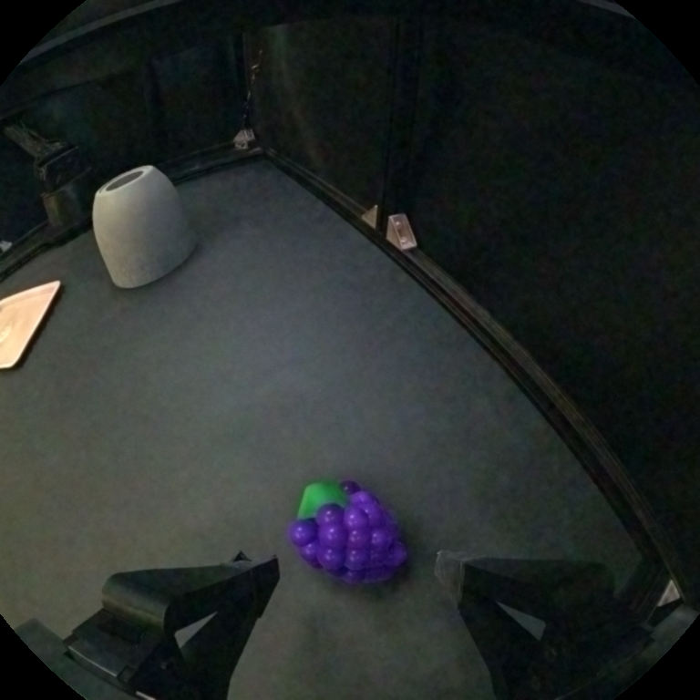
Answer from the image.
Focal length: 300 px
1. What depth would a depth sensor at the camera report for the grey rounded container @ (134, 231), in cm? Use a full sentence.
Along the camera's viewing axis, the grey rounded container @ (134, 231) is 23.6 centimeters out.
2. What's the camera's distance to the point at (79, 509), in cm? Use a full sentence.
The point at (79, 509) has a depth from the camera of 13.8 centimeters.
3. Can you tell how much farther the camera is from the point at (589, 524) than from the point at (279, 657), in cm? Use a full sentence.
The depth gap between the point at (279, 657) and the farther point at (589, 524) is 4.2 centimeters.
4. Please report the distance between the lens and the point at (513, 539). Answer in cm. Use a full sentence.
The camera's distance to the point at (513, 539) comes out to 14.7 centimeters.
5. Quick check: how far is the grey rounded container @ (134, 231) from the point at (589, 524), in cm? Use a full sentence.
The distance of the grey rounded container @ (134, 231) from the point at (589, 524) is about 47.4 centimeters.
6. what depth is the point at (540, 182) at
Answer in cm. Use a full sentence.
The point at (540, 182) lies at roughly 16.2 centimeters from the camera.
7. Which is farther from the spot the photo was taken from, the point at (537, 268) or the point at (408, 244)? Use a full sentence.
In terms of distance to the camera, between the point at (537, 268) and the point at (408, 244) the larger belongs to the point at (408, 244).
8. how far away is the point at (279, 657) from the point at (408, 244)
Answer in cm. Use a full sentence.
Going straight from the point at (408, 244) to the point at (279, 657) covers 35.3 centimeters.
